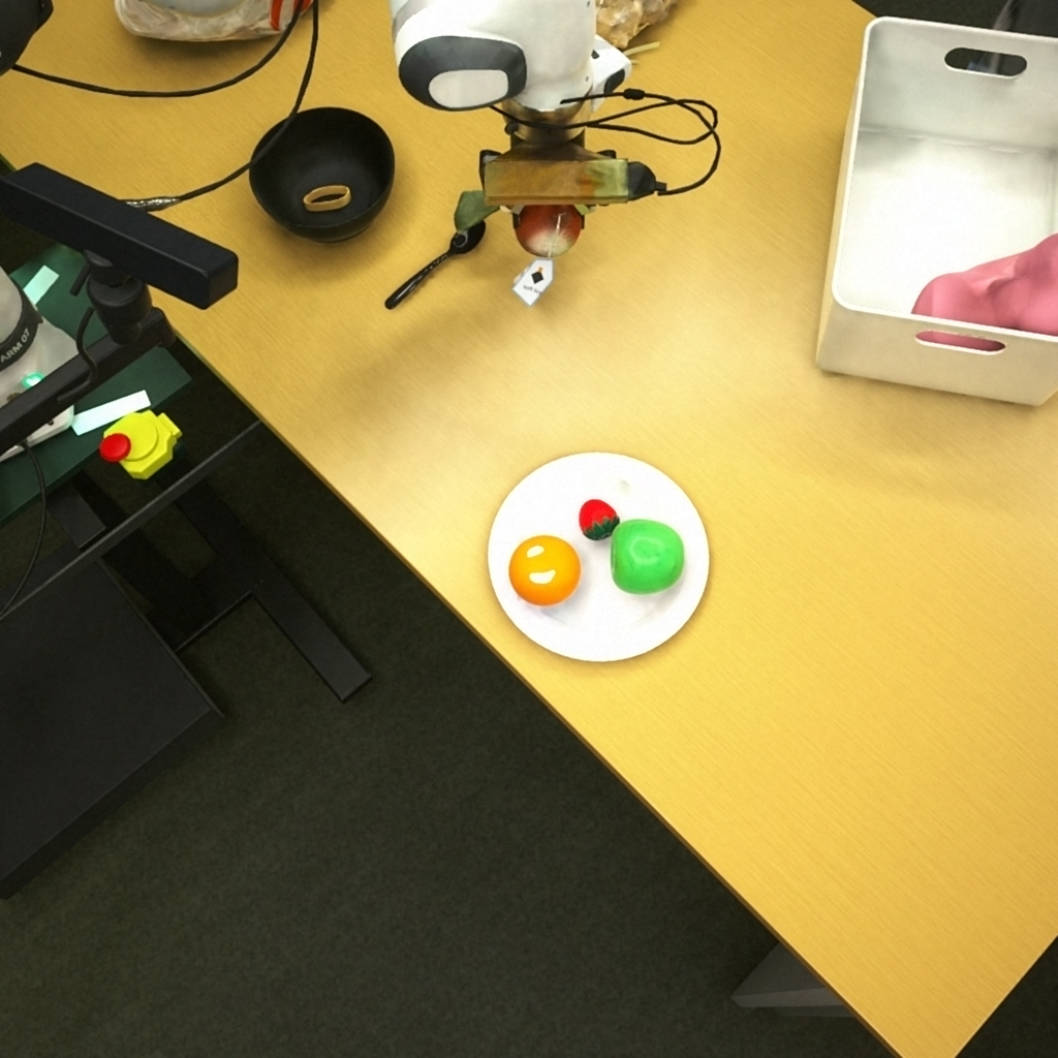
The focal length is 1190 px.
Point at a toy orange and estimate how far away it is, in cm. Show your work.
Pixel: (554, 571)
Edges: (508, 570), (581, 570)
Apparent size = 581 - 508 = 73 px
True size ~ 7.4 cm
Distance = focal length * true size / apparent size = 1190 * 7.4 / 73 = 120.6 cm
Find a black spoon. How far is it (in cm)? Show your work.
Pixel: (468, 239)
Edges: (385, 300), (485, 224)
Apparent size = sqrt((485 - 385)**2 + (300 - 224)**2) = 126 px
True size ~ 14.8 cm
Distance = focal length * true size / apparent size = 1190 * 14.8 / 126 = 139.8 cm
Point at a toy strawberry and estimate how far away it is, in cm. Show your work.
Pixel: (602, 514)
Edges: (585, 537), (608, 503)
Apparent size = sqrt((608 - 585)**2 + (537 - 503)**2) = 41 px
True size ~ 4.2 cm
Distance = focal length * true size / apparent size = 1190 * 4.2 / 41 = 121.9 cm
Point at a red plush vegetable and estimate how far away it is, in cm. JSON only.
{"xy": [557, 234], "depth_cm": 127.6}
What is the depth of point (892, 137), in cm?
143.1
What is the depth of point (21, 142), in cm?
149.4
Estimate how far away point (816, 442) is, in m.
1.288
